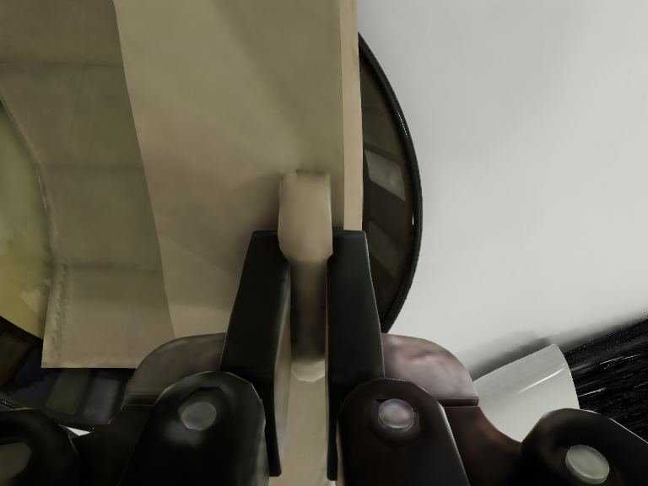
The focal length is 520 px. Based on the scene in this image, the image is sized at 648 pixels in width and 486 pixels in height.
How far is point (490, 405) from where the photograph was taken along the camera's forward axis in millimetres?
258

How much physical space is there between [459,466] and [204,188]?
61 mm

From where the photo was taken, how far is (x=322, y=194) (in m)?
0.08

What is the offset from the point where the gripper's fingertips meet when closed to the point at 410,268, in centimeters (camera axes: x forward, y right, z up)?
(7.0, 3.1, -0.3)

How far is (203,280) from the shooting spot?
103mm

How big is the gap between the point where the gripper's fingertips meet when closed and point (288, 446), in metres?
0.06

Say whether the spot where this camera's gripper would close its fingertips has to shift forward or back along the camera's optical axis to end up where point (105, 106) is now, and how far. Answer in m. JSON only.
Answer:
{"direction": "forward", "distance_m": 0.081}

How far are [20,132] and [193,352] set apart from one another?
6.42 inches

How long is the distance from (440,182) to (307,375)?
0.14 m

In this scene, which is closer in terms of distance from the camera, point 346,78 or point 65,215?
point 346,78

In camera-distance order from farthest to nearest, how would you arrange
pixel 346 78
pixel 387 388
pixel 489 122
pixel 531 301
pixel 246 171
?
pixel 531 301, pixel 489 122, pixel 346 78, pixel 246 171, pixel 387 388

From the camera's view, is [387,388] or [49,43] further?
[49,43]

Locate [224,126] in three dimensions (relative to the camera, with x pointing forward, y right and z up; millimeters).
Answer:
(84, -16, 19)

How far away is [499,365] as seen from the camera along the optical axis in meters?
0.28

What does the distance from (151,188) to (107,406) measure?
162 millimetres

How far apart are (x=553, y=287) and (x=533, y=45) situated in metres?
0.12

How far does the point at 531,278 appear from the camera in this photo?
250 mm

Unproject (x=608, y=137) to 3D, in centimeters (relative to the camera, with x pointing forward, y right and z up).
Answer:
(21.1, 11.6, 4.3)

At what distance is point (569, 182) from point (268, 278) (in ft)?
0.60

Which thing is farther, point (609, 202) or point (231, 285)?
point (609, 202)

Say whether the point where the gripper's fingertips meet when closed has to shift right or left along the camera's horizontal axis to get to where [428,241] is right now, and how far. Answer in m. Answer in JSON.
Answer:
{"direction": "right", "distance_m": 0.051}

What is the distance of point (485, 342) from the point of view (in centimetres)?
27.2

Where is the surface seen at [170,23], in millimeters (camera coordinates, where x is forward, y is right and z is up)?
(77, -23, 33)

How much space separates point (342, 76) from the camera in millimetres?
133

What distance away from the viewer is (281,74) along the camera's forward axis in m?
0.08

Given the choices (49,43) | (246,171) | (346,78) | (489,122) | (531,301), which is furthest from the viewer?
(531,301)

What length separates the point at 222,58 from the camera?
0.261ft
